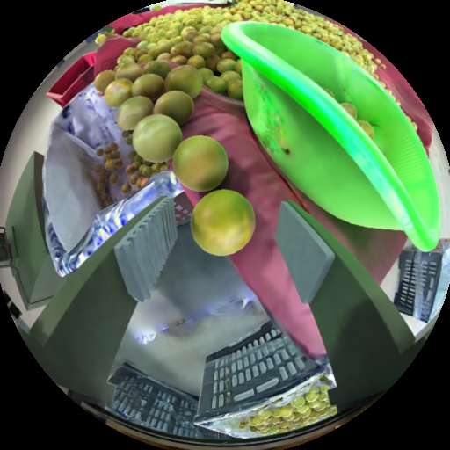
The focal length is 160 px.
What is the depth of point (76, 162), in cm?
32.3
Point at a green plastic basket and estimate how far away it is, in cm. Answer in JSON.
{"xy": [287, 119], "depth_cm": 6.3}
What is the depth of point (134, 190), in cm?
47.2
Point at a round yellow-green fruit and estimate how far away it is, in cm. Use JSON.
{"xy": [224, 222], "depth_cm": 7.6}
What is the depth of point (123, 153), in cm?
48.1
